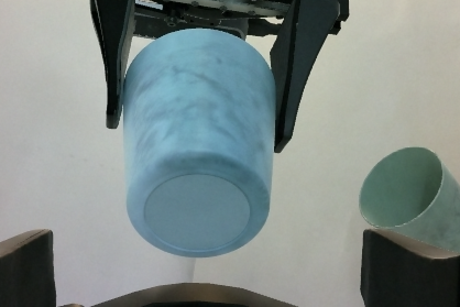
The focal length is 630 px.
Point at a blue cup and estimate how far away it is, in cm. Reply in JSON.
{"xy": [198, 207], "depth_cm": 24.3}
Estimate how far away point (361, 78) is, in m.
0.76
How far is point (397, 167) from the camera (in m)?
0.52
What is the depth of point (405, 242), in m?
0.16
